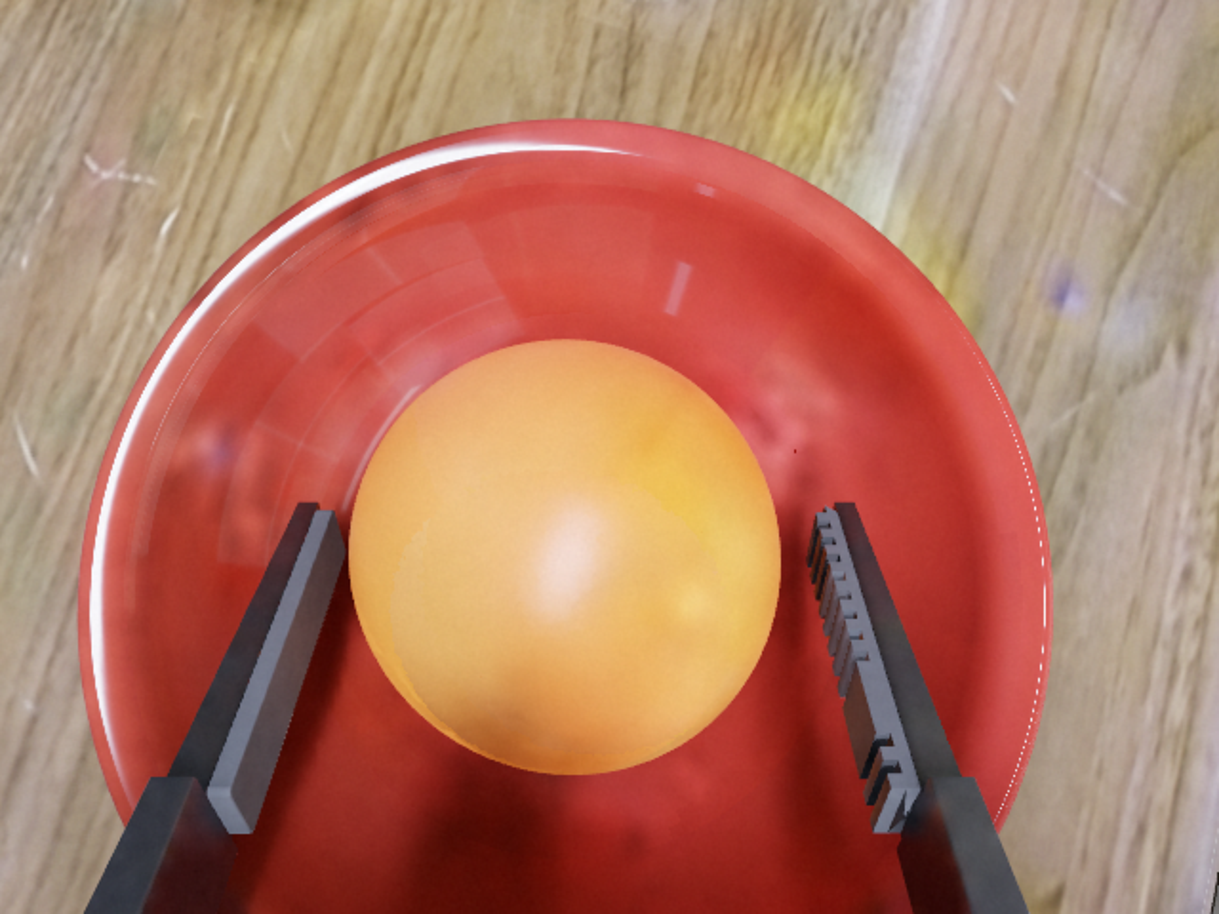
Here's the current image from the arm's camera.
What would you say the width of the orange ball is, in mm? 68 mm
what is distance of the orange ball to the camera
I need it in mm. 118 mm
